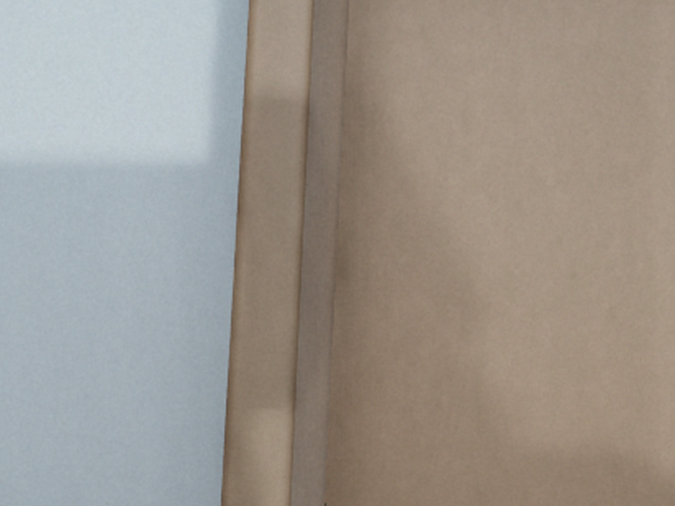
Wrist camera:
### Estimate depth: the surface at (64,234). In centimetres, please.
The distance between the lens and the surface at (64,234) is 15.1 centimetres.

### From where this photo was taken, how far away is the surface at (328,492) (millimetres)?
Looking through the camera, the surface at (328,492) is about 142 millimetres away.

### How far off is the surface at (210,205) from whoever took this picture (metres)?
Measured from the camera, the surface at (210,205) is 0.151 metres away.

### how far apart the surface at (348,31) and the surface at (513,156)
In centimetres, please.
The actual distance between the surface at (348,31) and the surface at (513,156) is close to 3.1 centimetres.

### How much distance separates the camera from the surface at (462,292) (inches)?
The estimated depth of the surface at (462,292) from the camera is 5.7 inches.

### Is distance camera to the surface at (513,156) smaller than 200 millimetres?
yes

